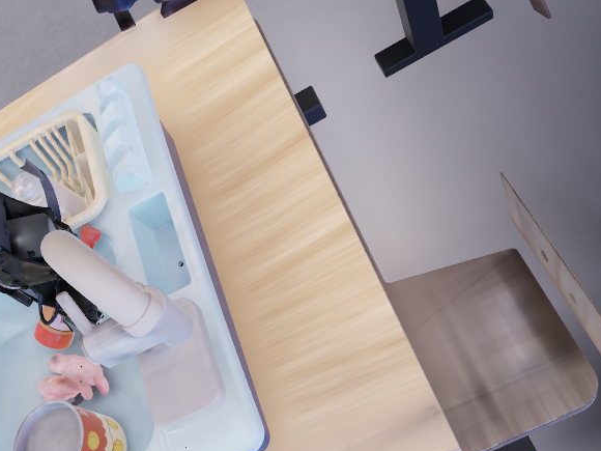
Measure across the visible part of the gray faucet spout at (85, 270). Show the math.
Physical size ≈ 7.3 cm
Edge pixels: (43, 239), (156, 323)
Size in pixels = √((156 - 43)² + (323 - 239)²) = 141 px
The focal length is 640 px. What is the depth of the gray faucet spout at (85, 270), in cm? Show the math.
Distance = focal length × physical size / size in pixels = 640 × 7.3 / 141 = 33.1 cm
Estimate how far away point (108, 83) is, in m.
0.573
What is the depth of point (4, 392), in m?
0.582
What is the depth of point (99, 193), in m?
0.539
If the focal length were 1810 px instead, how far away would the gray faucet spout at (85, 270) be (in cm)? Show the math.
Distance = focal length × physical size / size in pixels = 1810 × 7.3 / 141 = 93.7 cm
